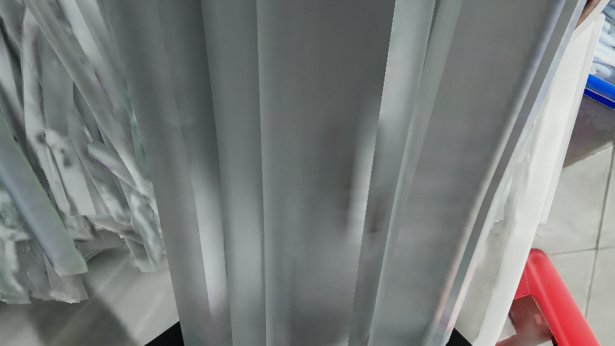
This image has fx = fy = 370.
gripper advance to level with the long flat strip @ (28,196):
19.2 cm
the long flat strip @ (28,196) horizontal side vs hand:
Left
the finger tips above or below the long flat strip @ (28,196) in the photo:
Below
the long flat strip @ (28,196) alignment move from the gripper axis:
Left: 26.4 cm, down: 6.0 cm
